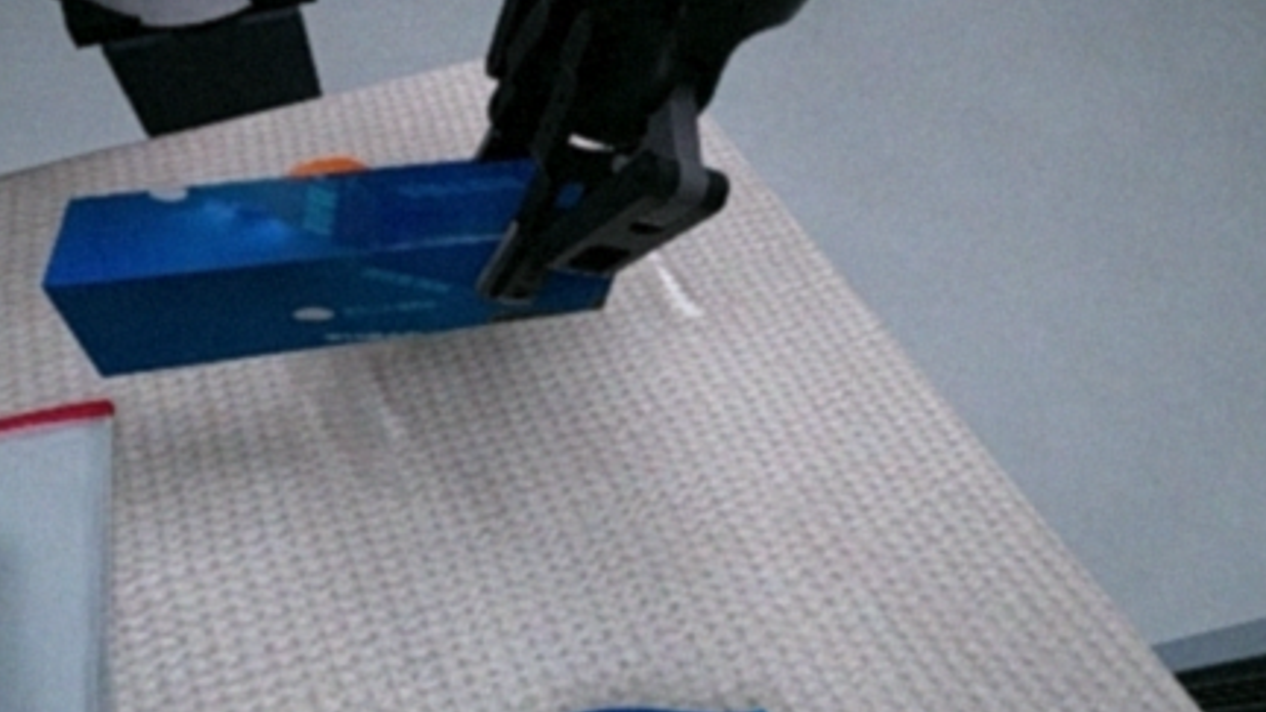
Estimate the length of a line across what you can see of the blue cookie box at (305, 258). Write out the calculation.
Real size ~ 14.5 cm
Edges: (46, 293), (500, 232)
Size in pixels = sqrt((500 - 46)**2 + (293 - 232)**2) = 458 px
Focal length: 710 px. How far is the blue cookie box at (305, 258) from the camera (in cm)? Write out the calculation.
Depth = focal length * real size / size in pixels = 710 * 14.5 / 458 = 22.5 cm
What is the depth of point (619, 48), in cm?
19.1
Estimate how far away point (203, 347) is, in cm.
26.0
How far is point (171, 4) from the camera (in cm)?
49.3
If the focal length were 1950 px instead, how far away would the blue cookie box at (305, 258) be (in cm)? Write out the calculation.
Depth = focal length * real size / size in pixels = 1950 * 14.5 / 458 = 61.7 cm
